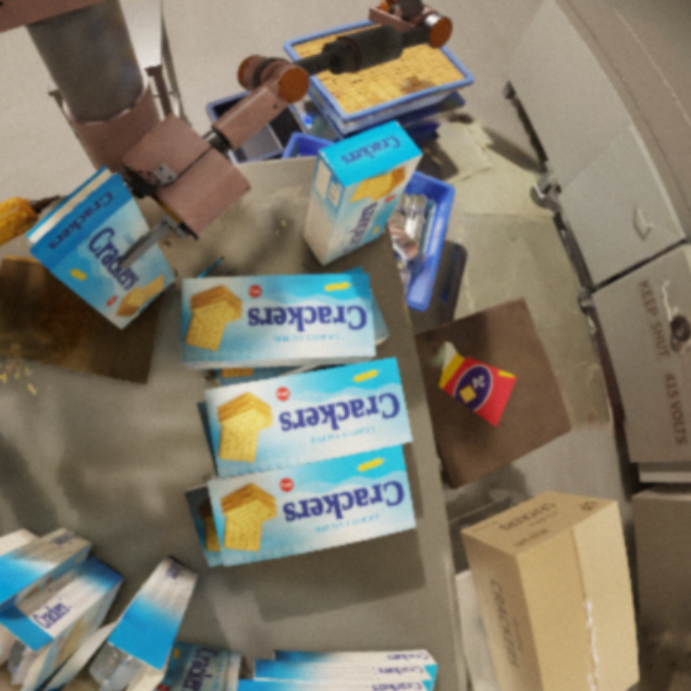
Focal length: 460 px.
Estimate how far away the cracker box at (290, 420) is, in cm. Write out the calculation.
True size ≈ 24.4 cm
Edges: (212, 434), (403, 400)
Size in pixels = √((403 − 212)² + (434 − 400)²) = 194 px
Distance from the camera = focal length × true size / size in pixels = 460 × 24.4 / 194 = 57.9 cm
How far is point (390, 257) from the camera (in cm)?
73.5
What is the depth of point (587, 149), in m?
1.334
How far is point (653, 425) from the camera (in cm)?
124.0
